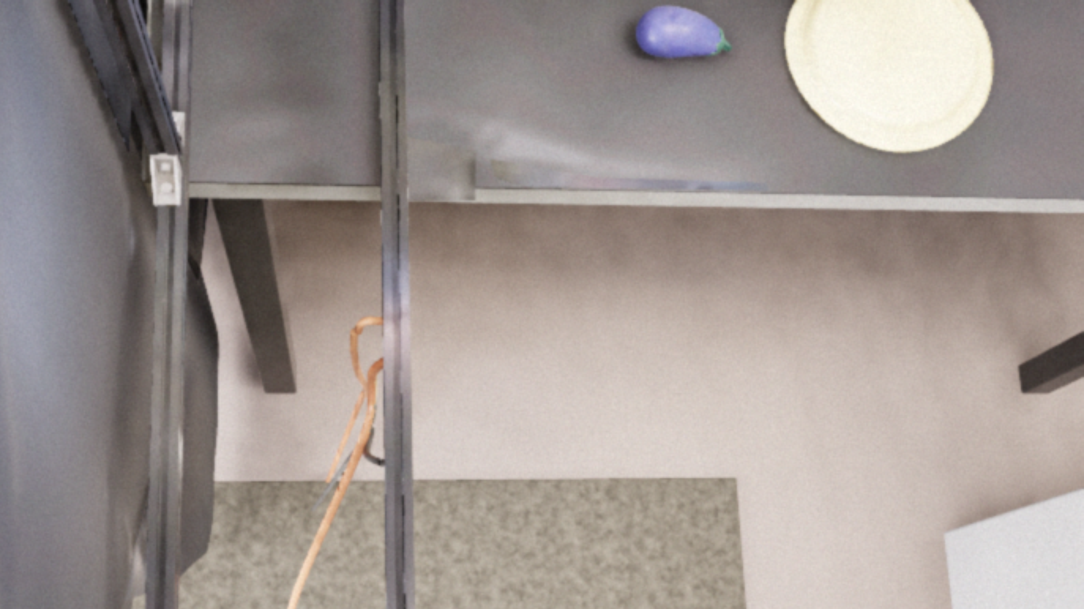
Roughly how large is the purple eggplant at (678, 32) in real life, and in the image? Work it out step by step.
Real size ≈ 7.1 cm
Endpoints: (635, 32), (722, 32)
Apparent size = 722 - 635 = 87 px
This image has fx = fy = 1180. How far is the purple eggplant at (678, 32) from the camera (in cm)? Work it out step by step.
Distance = focal length * real size / apparent size = 1180 * 7.1 / 87 = 96.3 cm
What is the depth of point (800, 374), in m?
1.707
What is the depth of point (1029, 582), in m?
1.462
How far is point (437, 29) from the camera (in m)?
0.942
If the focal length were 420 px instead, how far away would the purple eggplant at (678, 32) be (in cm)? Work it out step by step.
Distance = focal length * real size / apparent size = 420 * 7.1 / 87 = 34.3 cm
